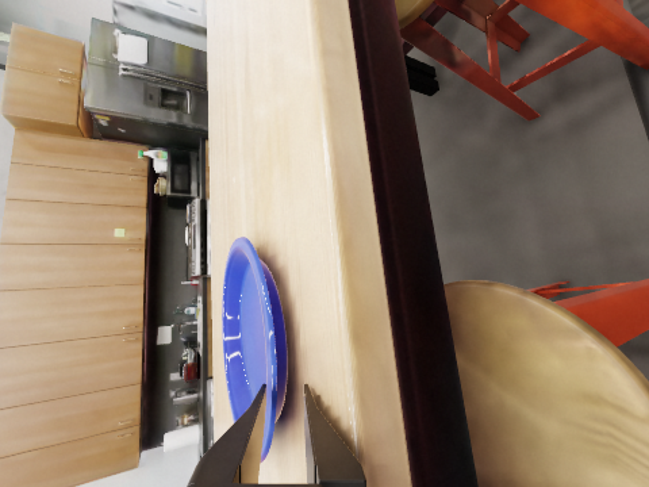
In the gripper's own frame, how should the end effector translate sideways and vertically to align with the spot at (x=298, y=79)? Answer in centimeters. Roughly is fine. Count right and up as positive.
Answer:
[1, 24]
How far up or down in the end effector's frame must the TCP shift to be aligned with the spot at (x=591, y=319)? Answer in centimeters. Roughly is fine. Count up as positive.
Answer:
1
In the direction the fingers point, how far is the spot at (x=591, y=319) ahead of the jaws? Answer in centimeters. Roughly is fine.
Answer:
14
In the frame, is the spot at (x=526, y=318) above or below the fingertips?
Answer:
above
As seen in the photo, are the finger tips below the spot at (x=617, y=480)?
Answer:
no
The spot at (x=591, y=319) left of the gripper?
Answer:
no
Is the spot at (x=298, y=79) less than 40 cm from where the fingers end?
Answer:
yes
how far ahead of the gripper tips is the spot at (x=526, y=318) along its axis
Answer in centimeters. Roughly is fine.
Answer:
14
